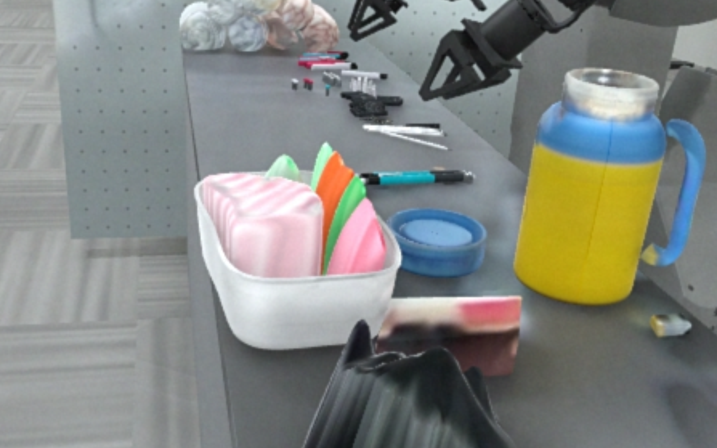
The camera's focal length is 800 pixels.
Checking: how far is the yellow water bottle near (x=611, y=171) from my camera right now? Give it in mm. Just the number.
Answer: 628
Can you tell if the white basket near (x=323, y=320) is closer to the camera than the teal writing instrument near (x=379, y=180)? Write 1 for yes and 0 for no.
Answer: 1
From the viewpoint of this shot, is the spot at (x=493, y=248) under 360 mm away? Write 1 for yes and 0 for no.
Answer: 0
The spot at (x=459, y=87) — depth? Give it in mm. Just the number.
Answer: 939
